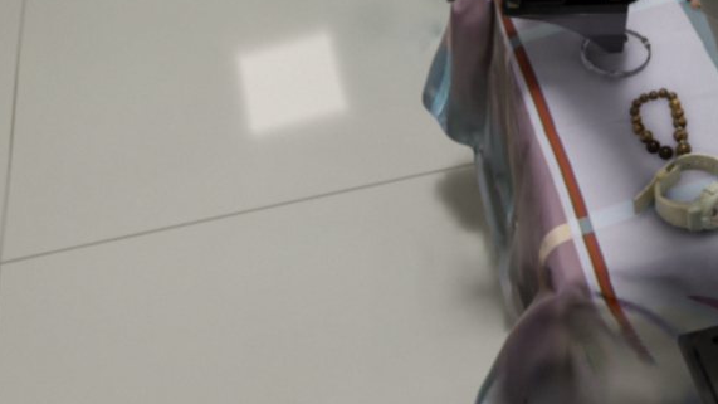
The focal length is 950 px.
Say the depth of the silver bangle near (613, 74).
0.8 m

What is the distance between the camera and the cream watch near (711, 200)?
0.7 m

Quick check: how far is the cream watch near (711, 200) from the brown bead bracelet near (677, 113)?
0.1 m

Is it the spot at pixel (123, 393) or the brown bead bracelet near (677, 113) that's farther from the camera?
the spot at pixel (123, 393)

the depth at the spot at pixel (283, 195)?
1.3 m

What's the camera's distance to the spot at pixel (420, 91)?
1.4 m

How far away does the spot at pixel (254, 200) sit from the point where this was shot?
1.4 m

